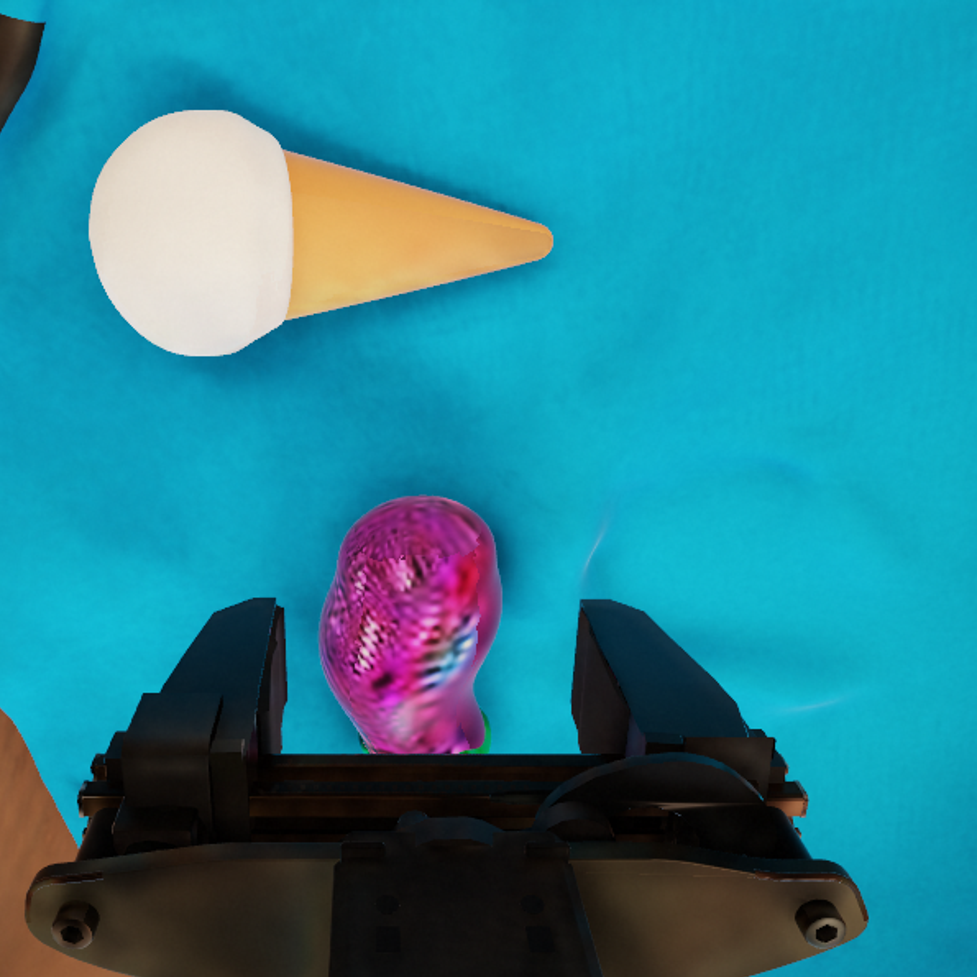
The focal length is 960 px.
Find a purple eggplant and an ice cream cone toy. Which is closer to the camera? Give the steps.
Purple eggplant: at (412, 564), depth ~ 16.6 cm
Ice cream cone toy: at (224, 258), depth ~ 14.0 cm
Compare the depths: 14.0 < 16.6
Closer: ice cream cone toy
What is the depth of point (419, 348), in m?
0.184
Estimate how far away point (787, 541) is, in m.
0.199
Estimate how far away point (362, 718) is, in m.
0.183
